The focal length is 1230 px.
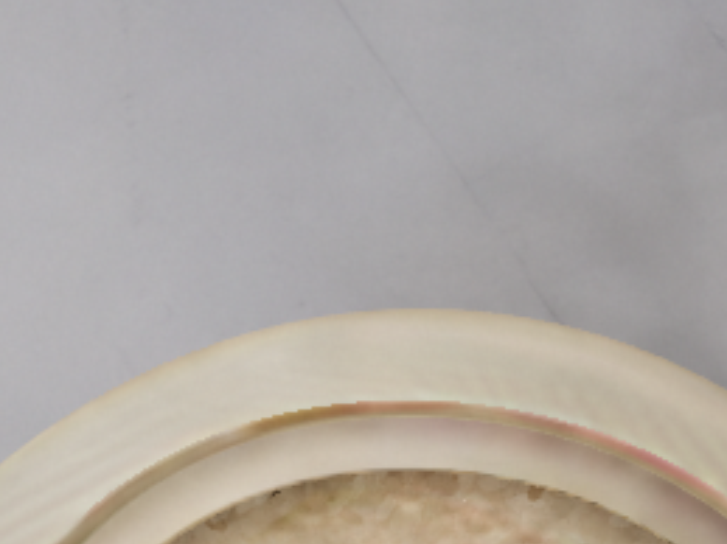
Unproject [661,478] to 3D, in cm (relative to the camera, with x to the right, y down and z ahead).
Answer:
(4.8, 3.4, 19.6)

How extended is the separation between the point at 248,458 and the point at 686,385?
0.072m

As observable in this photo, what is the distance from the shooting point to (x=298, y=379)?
19.9 cm

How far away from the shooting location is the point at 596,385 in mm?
194

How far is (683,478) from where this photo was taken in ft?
0.626

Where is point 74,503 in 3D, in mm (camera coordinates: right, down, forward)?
(-44, 35, 197)

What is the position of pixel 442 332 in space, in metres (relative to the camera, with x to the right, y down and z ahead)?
(0.013, 0.010, 0.199)

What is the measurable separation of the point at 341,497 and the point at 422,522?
0.046 ft

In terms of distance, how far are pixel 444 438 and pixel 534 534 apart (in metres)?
0.021

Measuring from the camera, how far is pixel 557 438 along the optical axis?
199 mm

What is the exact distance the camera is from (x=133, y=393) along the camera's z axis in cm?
20.2

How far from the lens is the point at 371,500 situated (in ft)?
0.669

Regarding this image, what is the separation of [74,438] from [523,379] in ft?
0.232

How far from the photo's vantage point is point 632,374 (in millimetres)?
194

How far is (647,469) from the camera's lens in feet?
0.644

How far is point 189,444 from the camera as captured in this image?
19.8 centimetres
